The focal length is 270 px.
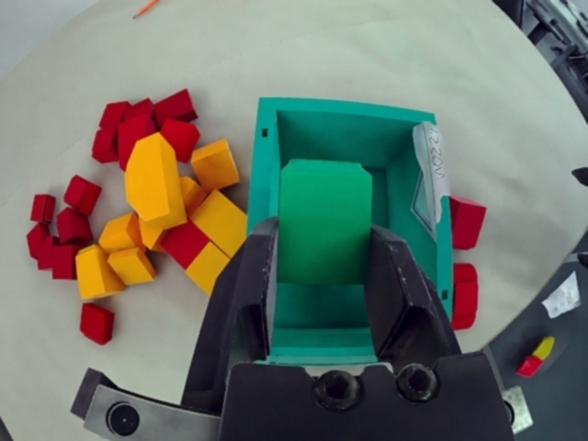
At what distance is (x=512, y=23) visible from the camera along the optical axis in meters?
0.309

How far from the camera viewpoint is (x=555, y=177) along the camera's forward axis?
0.238 m

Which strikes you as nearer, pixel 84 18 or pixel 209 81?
pixel 209 81

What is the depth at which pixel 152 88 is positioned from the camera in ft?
0.821

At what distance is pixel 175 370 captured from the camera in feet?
0.637

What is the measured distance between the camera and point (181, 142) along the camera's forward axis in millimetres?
210

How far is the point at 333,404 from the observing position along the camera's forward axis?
2.4cm

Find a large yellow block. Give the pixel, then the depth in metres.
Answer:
(155, 170), 0.163 metres

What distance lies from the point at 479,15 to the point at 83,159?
662 millimetres

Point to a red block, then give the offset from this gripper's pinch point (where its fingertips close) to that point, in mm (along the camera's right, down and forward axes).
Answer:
(91, 323), offset (-199, 96, 79)

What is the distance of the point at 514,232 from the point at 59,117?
23.06 inches

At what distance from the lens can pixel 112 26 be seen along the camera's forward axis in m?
0.282

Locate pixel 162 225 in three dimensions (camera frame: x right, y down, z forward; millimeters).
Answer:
(-94, 4, 175)

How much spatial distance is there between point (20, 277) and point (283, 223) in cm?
36.7

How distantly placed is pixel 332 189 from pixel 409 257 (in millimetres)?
35

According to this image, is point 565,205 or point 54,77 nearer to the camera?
point 565,205

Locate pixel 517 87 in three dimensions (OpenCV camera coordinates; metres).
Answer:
(0.337, -0.200, 0.266)

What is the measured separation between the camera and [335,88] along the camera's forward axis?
9.82 inches

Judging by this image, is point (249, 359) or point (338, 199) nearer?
point (249, 359)

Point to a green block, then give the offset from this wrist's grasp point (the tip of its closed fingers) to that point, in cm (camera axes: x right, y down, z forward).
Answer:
(324, 193), offset (0.0, -0.9, -1.7)
